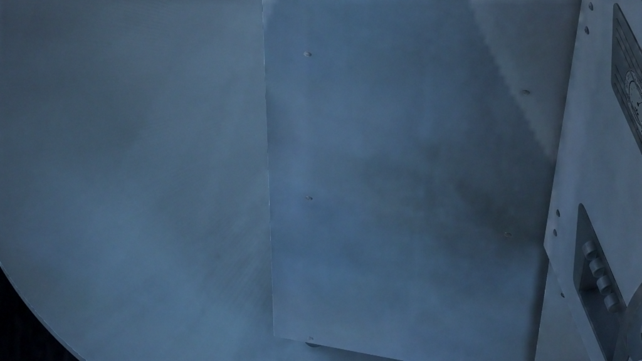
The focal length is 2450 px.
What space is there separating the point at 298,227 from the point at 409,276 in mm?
124

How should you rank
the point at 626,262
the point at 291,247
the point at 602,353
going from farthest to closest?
the point at 291,247 > the point at 602,353 > the point at 626,262

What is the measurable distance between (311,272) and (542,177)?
33.2 cm

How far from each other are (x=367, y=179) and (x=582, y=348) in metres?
0.309

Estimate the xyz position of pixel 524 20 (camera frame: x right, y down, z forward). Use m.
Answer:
(0.167, -0.131, 2.018)

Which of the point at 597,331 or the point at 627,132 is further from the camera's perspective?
the point at 597,331

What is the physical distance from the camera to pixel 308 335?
2.570 metres

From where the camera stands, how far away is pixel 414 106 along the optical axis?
216.0 cm

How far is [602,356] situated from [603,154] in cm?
25.1

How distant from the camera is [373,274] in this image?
243.1 cm

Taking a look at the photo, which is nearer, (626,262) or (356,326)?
(626,262)

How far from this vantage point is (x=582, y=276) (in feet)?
7.188

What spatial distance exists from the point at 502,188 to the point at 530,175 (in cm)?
3.9

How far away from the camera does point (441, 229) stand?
2.328 meters

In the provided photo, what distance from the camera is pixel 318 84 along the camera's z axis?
2.163 meters

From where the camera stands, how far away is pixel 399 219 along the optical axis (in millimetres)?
2329

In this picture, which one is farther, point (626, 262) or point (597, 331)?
point (597, 331)

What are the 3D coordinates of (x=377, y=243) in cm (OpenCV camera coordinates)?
(5.4, 6.1, 237.7)

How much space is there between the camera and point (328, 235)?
2.385 m

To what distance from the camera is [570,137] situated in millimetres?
2109

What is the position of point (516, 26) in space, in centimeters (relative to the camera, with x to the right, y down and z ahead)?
(16.2, -12.8, 202.6)

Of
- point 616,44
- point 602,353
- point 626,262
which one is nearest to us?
point 616,44

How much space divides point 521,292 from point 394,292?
13.4 centimetres
